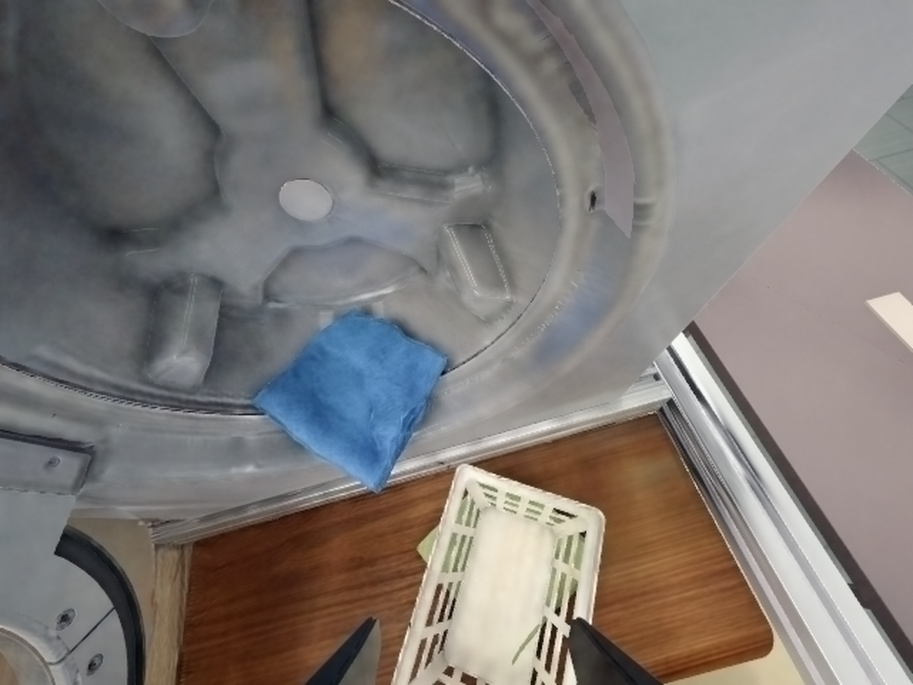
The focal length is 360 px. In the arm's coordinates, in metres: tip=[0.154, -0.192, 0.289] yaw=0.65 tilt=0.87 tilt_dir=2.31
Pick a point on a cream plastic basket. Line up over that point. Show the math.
Cream plastic basket: at (509, 594)
Going straight down, the gripper lands at: (490, 564)
Gap right in the picture: about 0.014 m
Gap up in the picture: about -0.019 m
Picture right, in the arm's axes = (cos(yaw), sin(yaw)) = (cos(0.65), sin(0.65)) = (0.796, 0.605)
Picture up, in the arm's axes = (-sin(yaw), cos(yaw)) = (-0.605, 0.796)
Move = gap right * picture right + gap up * picture up = 0.014 * (0.796, 0.605) + (-0.019) * (-0.605, 0.796) = (0.023, -0.007) m
Goal = tip + move = (0.154, -0.192) + (0.023, -0.007) = (0.177, -0.199) m
Length of the move = sqrt(0.023^2 + (-0.007)^2) = 0.024 m
Lined up already (within 0.02 m)? 0.024 >= 0.02, so no
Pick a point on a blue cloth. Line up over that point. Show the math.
Blue cloth: at (364, 374)
Going straight down, the gripper lands at: (490, 564)
Gap right in the picture: about -0.081 m
Gap up in the picture: about 0.121 m
Picture right, in the arm's axes = (cos(yaw), sin(yaw)) = (cos(0.65), sin(0.65)) = (0.796, 0.605)
Picture up, in the arm's axes = (-sin(yaw), cos(yaw)) = (-0.605, 0.796)
Move = gap right * picture right + gap up * picture up = -0.081 * (0.796, 0.605) + 0.121 * (-0.605, 0.796) = (-0.138, 0.047) m
Goal = tip + move = (0.154, -0.192) + (-0.138, 0.047) = (0.016, -0.145) m
Length of the move = sqrt((-0.138)^2 + 0.047^2) = 0.146 m
Lined up already (within 0.02 m)? 0.146 >= 0.02, so no
